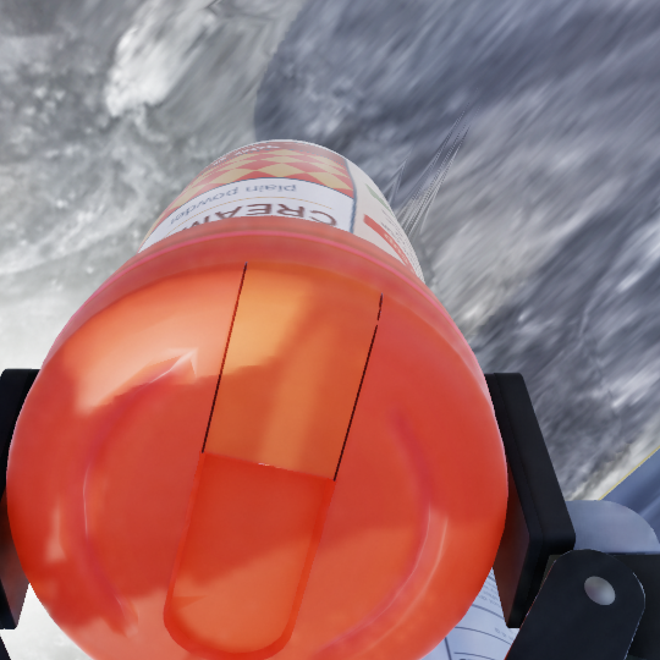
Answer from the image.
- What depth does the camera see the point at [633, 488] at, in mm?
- Approximately 1322 millimeters.
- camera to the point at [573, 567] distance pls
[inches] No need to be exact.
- About 5 inches from the camera.
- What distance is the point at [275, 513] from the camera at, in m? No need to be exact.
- Estimated at 0.12 meters.
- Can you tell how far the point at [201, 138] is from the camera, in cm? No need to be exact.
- The depth is 33 centimeters.
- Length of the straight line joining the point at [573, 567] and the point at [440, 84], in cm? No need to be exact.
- Roughly 24 centimeters.
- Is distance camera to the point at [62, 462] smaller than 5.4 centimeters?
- no
